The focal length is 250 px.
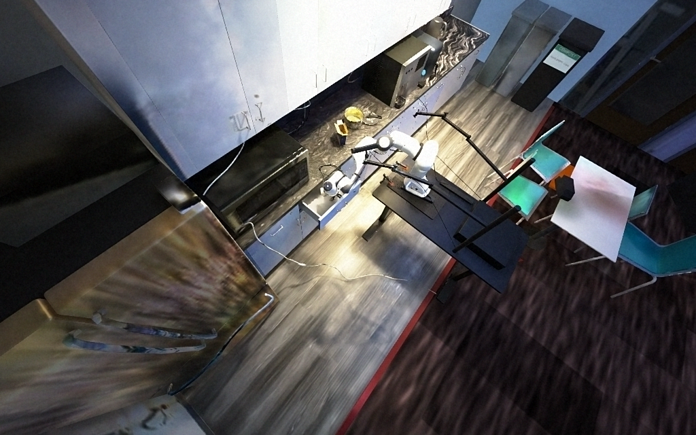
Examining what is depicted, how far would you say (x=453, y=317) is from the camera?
2.44 meters

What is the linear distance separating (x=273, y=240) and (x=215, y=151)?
0.82 m

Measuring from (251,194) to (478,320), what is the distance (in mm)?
2366

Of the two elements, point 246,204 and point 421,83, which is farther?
point 421,83

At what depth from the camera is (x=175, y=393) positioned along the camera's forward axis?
145.4 centimetres

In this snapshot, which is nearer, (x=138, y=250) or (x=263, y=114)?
(x=138, y=250)

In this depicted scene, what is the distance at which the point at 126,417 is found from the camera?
4.480 feet

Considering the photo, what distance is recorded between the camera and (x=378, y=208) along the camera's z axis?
9.517 ft

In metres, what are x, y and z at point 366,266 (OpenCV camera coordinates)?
(0.183, 0.493, 2.576)

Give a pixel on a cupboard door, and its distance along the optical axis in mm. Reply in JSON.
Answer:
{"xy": [257, 55], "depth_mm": 1175}

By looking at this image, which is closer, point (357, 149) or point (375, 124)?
point (357, 149)

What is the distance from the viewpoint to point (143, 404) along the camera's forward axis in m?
1.54

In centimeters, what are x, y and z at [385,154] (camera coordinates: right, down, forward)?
(43.9, -73.1, 295.2)

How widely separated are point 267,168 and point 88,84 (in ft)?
2.60

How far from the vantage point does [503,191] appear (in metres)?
2.62

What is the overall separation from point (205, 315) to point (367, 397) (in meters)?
1.53

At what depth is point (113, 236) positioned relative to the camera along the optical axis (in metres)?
0.70

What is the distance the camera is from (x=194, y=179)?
1431mm
